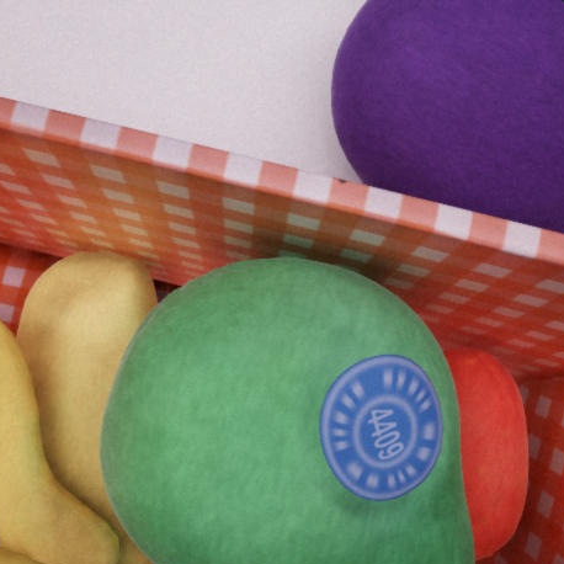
Q1. Work out how far the green plush toy at (360, 441) is from the camera's viewpoint. Use centimetres. Answer in JSON.
A1. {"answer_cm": 11.0}

Q2. How far should I advance the hand so its fingertips are level with the spot at pixel (527, 113), in centimetres? Answer in JSON.
A2. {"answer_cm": 5.3}

Q3. Which way and how far, horizontally and vertically, to line the fingers up with the green plush toy at (360, 441), in centimetres? Answer in JSON. Count right and down as positive.
A3. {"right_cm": 1.4, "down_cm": -0.9}

Q4. How far does the spot at pixel (57, 494) sit from the gripper fingertips, in centimetres? Answer in JSON.
A4. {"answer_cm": 5.7}

